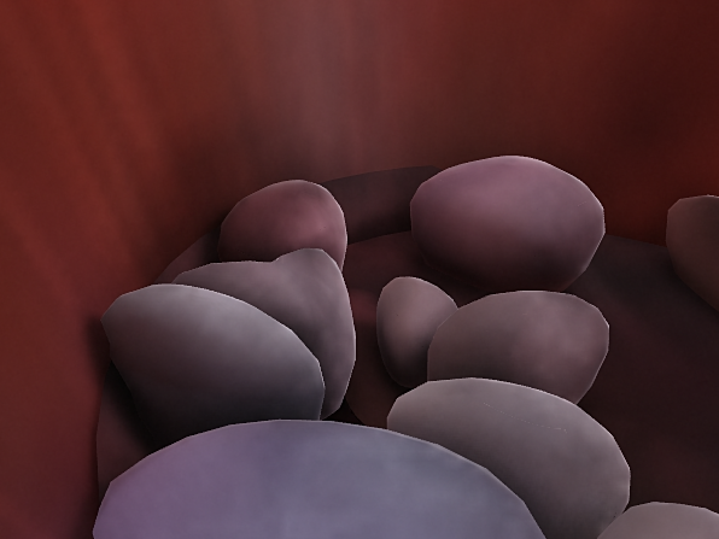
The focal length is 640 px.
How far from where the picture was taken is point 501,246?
0.512ft

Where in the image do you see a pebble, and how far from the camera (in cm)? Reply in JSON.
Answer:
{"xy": [481, 229], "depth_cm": 15.7}

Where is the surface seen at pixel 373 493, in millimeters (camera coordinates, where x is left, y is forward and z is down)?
(-1, 69, 24)

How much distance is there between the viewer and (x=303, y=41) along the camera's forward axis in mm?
174

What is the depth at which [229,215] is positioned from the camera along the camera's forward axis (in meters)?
0.145

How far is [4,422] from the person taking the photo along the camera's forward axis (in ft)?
0.218

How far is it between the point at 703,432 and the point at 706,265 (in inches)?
2.28

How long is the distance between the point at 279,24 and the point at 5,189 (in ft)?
0.326

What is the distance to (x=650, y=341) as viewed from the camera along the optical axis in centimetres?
15.3

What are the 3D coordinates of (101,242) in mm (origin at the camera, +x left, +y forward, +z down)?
(47, 113, -5)

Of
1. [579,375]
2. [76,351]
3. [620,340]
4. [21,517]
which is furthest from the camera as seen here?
[620,340]

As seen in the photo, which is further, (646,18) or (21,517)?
(646,18)

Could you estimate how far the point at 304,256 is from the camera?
0.413ft

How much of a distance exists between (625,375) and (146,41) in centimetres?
12.6

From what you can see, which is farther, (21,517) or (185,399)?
(185,399)

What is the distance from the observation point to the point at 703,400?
13.5 cm

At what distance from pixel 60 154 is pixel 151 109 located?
32 millimetres

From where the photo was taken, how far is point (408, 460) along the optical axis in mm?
77
